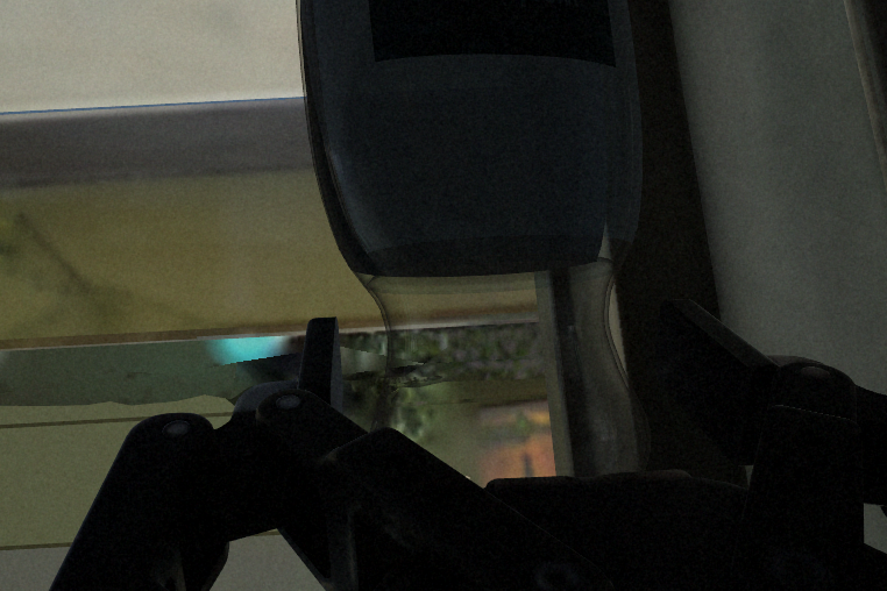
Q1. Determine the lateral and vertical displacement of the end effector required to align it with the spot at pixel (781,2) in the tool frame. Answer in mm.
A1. right by 83 mm / up by 80 mm

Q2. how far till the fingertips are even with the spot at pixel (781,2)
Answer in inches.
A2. 1.4 in

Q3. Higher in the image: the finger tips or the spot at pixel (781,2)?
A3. the spot at pixel (781,2)

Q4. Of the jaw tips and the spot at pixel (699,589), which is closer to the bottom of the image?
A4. the spot at pixel (699,589)

